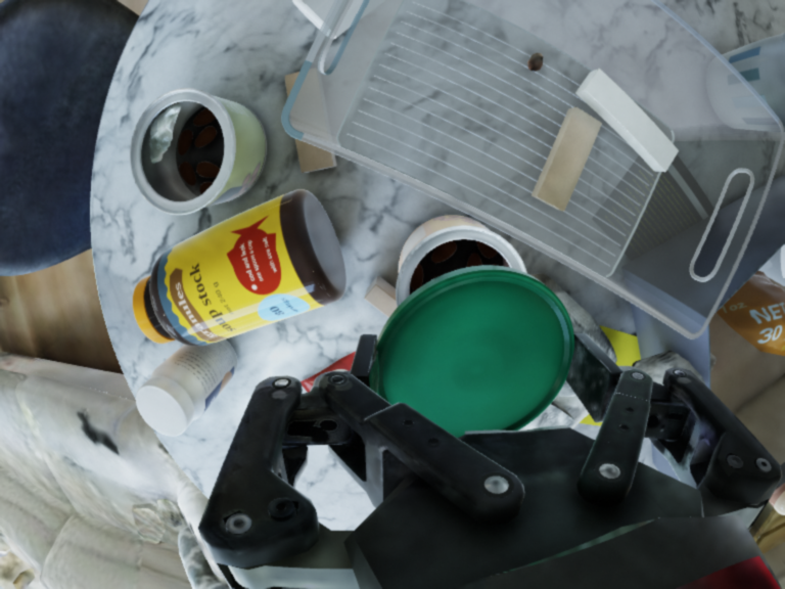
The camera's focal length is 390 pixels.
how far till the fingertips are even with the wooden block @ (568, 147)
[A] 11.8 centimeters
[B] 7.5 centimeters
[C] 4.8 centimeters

[A]

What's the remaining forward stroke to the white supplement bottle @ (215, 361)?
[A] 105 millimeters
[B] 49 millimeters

[A]

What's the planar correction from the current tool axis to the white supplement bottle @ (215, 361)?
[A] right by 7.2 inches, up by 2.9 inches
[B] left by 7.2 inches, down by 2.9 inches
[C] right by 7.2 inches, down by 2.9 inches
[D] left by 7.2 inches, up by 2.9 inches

[B]

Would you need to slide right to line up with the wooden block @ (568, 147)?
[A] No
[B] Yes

[B]

